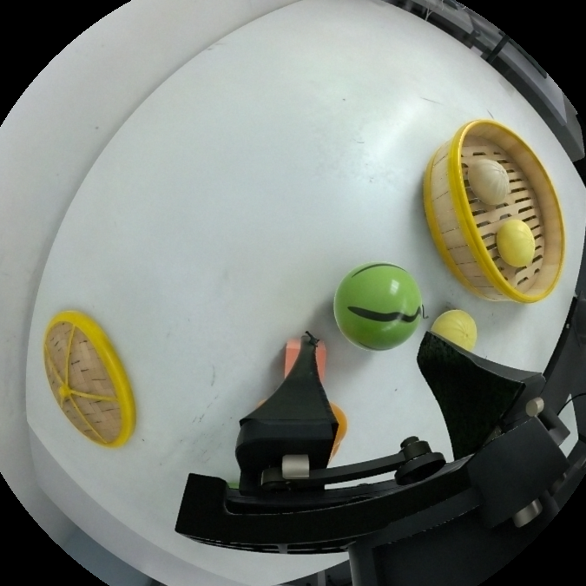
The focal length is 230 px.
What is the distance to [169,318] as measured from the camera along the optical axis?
0.23 m

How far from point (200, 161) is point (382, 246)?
0.22 metres

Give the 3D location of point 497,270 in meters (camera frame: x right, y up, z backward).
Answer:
(0.186, 0.022, -0.156)

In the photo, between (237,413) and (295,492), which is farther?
(237,413)

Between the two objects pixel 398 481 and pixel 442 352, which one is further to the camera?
pixel 442 352

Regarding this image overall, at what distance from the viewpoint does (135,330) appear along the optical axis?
235 millimetres

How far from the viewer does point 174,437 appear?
23.9 centimetres

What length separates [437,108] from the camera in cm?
21.5

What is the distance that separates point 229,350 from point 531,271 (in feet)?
1.29

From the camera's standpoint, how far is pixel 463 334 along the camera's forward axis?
0.618 feet

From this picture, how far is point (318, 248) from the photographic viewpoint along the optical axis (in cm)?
22.7

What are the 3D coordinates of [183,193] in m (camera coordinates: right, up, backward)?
(-0.123, 0.113, -0.228)

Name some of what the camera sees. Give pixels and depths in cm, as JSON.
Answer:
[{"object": "woven steamer lid", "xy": [89, 385], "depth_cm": 21.3}, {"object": "yellow bun", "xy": [509, 233], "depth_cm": 17.0}, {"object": "green toy watermelon", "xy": [383, 301], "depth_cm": 15.2}, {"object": "steamer basket", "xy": [499, 145], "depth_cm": 18.4}, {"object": "white bun", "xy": [482, 173], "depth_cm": 16.5}]

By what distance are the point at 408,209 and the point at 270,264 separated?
0.525 ft

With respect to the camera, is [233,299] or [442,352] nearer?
[442,352]

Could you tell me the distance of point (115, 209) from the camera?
0.23 m

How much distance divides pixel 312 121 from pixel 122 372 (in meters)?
0.38

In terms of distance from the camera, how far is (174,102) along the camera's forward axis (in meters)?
0.22
